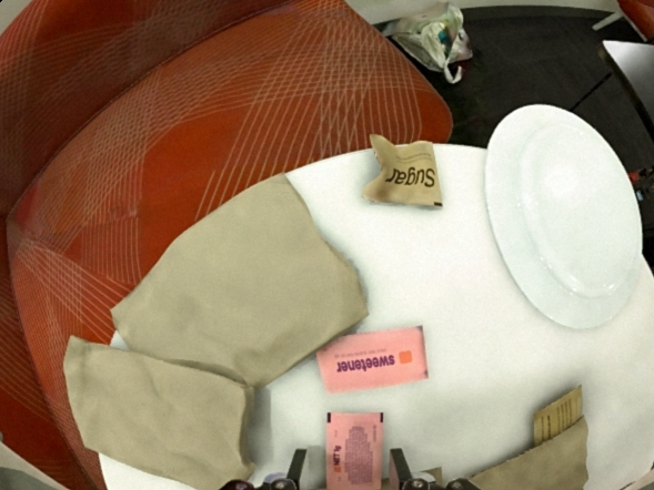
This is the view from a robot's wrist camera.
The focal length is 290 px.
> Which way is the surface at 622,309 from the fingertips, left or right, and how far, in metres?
0.237 metres right.
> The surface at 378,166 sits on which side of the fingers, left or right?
Right.
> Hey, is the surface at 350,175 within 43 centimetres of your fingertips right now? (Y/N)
Y.
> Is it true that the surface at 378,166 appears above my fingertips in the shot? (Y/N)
Y.
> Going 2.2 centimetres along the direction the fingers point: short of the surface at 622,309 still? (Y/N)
N.
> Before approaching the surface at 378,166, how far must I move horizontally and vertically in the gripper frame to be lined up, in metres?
0.019 metres right / 0.185 metres up.
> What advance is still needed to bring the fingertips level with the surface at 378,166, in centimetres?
About 0.6 centimetres.
